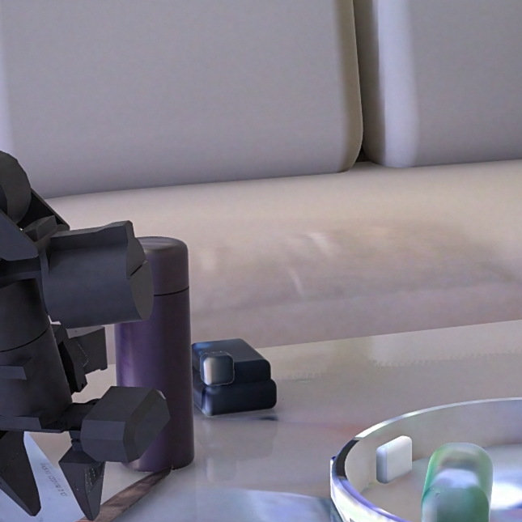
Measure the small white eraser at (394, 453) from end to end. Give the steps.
Real span ≈ 2.9 cm
Endpoints: (394, 439), (394, 479)
Apparent span = 479 − 439 = 40 px
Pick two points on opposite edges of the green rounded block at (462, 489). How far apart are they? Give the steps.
Real span ≈ 4.4 cm
Endpoints: (424, 483), (491, 494)
Apparent span = √((491 − 424)² + (494 − 483)²) = 68 px
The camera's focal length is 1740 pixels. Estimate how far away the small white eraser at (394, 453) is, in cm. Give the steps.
Depth = focal length × real span / apparent span = 1740 × 2.9 / 40 = 126.2 cm
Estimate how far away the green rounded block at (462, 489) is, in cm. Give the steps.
Depth = focal length × real span / apparent span = 1740 × 4.4 / 68 = 112.6 cm
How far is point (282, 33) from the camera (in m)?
2.94
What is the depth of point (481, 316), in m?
2.57
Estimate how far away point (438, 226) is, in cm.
264.7
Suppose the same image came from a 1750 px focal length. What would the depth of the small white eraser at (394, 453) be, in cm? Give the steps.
Depth = focal length × real span / apparent span = 1750 × 2.9 / 40 = 126.9 cm
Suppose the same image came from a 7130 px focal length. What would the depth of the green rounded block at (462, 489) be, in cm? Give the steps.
Depth = focal length × real span / apparent span = 7130 × 4.4 / 68 = 461.4 cm
